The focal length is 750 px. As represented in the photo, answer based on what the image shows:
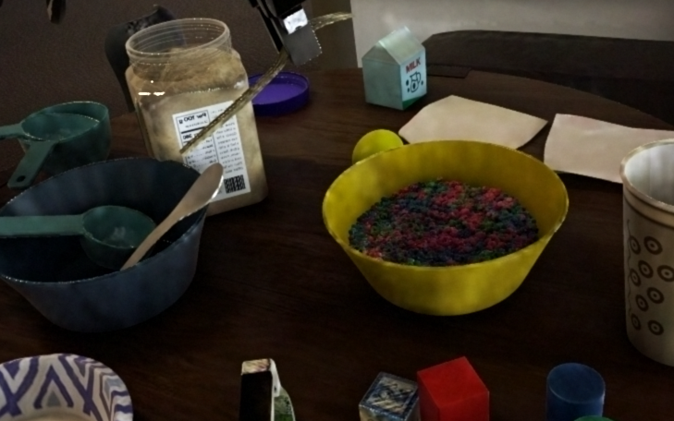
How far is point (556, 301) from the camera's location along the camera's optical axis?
535 mm

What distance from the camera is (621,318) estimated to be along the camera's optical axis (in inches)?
20.19

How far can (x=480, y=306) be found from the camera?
521 mm

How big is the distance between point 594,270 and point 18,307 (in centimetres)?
44.6

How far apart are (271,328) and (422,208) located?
0.153m

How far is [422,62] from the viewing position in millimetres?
829

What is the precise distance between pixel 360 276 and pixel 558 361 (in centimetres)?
16.6

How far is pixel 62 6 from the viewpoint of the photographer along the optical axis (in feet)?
1.079

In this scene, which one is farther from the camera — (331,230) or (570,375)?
(331,230)

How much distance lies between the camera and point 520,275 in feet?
1.685

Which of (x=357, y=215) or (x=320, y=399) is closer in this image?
(x=320, y=399)

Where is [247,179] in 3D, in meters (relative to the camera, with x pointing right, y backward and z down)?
(-0.080, -0.673, -0.028)

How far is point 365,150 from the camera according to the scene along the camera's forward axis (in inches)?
26.51

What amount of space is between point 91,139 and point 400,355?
1.329ft

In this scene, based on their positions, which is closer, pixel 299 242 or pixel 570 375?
pixel 570 375

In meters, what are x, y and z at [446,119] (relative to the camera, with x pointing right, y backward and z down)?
(0.112, -0.774, -0.094)

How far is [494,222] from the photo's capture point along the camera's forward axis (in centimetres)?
57.1
